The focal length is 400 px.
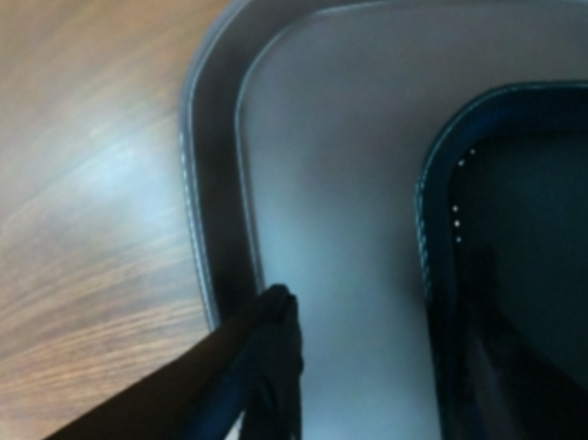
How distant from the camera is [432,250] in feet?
0.246

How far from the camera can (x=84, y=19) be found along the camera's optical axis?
15.1cm

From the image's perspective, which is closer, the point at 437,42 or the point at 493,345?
the point at 493,345

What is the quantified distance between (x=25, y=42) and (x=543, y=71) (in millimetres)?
233

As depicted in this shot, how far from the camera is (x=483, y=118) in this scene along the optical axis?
75 millimetres

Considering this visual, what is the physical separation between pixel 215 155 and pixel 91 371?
0.416ft

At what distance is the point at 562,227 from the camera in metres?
0.089

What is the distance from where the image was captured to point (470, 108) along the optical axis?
2.61 inches

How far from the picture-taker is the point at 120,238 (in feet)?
0.497

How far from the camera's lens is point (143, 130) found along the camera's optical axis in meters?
0.143

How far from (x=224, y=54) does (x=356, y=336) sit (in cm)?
9.8

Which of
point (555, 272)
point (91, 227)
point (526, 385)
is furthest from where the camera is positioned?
point (91, 227)

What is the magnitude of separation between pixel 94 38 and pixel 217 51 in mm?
79

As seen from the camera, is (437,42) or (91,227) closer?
(437,42)

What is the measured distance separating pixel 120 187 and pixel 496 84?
0.138 meters

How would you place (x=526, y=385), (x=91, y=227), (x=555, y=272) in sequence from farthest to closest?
(x=91, y=227)
(x=555, y=272)
(x=526, y=385)

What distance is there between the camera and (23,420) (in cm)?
20.3

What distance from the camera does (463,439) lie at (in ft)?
0.197

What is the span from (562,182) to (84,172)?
0.174 meters

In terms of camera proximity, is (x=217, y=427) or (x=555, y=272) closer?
(x=217, y=427)

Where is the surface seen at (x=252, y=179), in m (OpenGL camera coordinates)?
(-0.014, 0.013, -0.128)

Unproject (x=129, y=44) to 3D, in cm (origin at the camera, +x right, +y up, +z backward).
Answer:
(-7.0, 7.0, -14.3)

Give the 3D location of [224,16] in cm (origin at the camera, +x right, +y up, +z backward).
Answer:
(-2.4, 6.0, -10.9)
